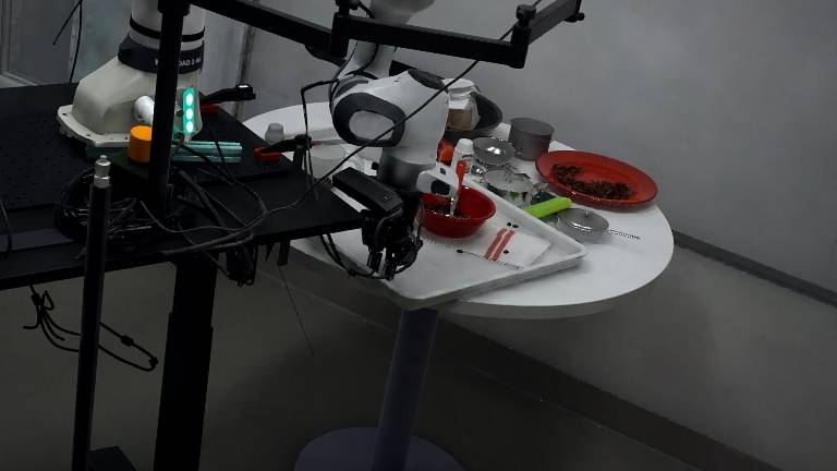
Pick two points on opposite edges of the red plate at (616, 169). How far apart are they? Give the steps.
Physical span ≈ 26.0 cm
Opposite edges: (535, 162), (657, 193)
Apparent span = √((657 - 535)² + (193 - 162)²) = 126 px
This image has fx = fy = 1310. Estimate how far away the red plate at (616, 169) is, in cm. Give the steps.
Depth = focal length × physical span / apparent span = 1310 × 26.0 / 126 = 270.3 cm
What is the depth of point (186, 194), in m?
1.892
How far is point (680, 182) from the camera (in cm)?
296.8
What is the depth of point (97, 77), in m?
1.993
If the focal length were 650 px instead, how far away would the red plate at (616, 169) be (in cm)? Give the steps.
Depth = focal length × physical span / apparent span = 650 × 26.0 / 126 = 134.1 cm
